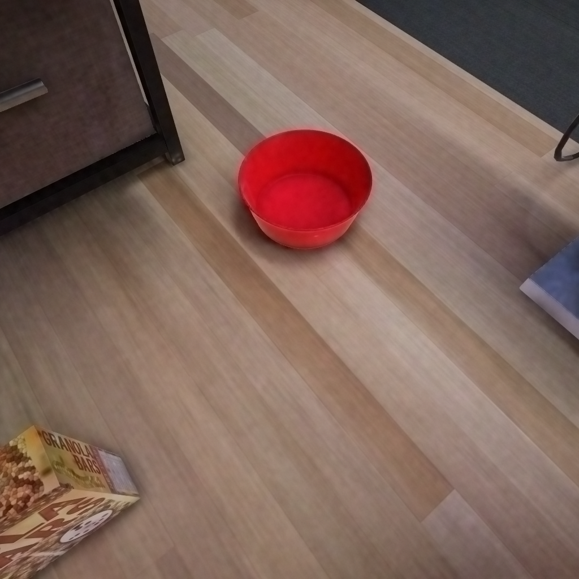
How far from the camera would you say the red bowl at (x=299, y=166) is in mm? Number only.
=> 434
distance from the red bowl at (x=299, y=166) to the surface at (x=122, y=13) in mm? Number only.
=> 195
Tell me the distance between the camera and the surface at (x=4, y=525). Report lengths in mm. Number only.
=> 192
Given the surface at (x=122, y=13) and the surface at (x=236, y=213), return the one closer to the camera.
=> surface at (x=122, y=13)
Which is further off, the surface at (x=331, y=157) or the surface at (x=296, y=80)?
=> surface at (x=296, y=80)
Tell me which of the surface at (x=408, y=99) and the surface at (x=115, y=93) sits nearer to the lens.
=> surface at (x=115, y=93)
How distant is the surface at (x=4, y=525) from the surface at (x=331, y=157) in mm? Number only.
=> 366
